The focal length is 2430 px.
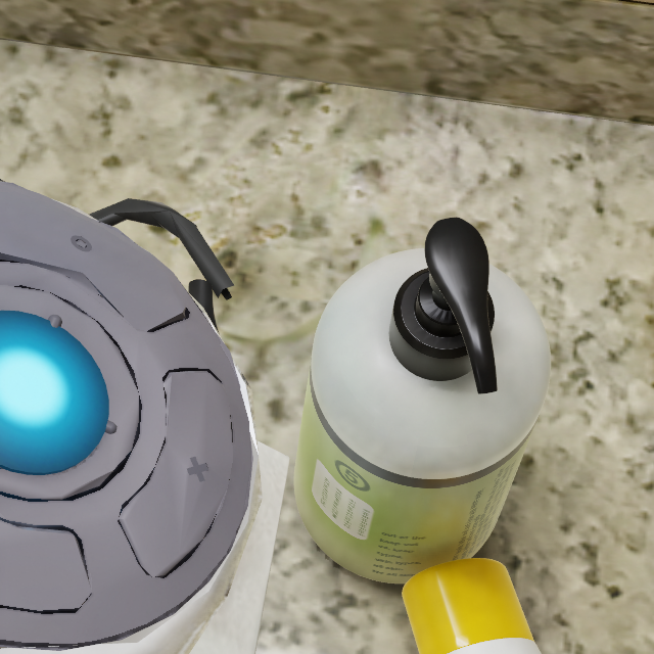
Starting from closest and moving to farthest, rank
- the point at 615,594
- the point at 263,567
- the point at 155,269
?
the point at 155,269 → the point at 263,567 → the point at 615,594

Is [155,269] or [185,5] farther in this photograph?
[185,5]

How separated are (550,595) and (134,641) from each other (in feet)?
1.27

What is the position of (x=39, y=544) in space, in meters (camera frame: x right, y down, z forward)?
(-0.036, 0.027, 0.307)

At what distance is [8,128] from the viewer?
819 millimetres

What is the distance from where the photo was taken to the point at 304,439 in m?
0.72

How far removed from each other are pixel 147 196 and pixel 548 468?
16.1 cm

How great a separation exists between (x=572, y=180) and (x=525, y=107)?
3.1cm

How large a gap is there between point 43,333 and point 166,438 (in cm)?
2.1

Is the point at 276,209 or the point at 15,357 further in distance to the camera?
the point at 276,209

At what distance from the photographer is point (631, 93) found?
81.5cm

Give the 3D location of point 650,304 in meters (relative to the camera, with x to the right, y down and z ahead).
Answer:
(0.108, -0.008, 0.809)

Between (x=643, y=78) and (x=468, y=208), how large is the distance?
0.07m

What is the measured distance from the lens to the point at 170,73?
0.83 m

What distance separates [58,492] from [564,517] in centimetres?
48.2

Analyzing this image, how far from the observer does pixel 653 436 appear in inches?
31.14

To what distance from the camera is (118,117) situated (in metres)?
0.82

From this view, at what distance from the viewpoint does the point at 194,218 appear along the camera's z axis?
2.660ft

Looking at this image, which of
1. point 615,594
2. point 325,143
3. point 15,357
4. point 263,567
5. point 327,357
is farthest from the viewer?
point 325,143

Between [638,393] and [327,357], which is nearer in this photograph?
[327,357]

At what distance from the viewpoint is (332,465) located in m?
0.70

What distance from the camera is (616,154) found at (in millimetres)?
829

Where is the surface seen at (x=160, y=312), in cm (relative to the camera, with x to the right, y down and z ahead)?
(-2.3, -0.2, 33.4)
